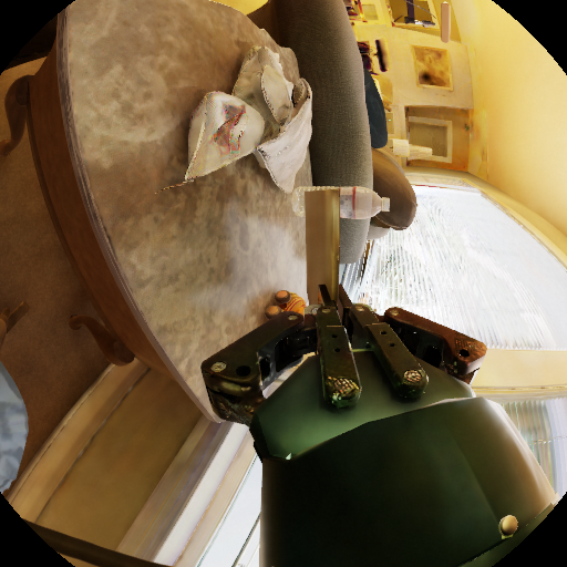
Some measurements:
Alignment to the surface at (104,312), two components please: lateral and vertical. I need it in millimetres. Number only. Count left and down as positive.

[+349, +104]

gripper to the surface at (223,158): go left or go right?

left

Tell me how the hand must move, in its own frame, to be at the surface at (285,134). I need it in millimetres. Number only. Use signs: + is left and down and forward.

[+32, -142, +140]

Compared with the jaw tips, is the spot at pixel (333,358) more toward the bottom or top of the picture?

Bottom.

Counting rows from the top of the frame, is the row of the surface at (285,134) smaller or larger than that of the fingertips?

Smaller.

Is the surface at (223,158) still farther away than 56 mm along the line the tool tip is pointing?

Yep.

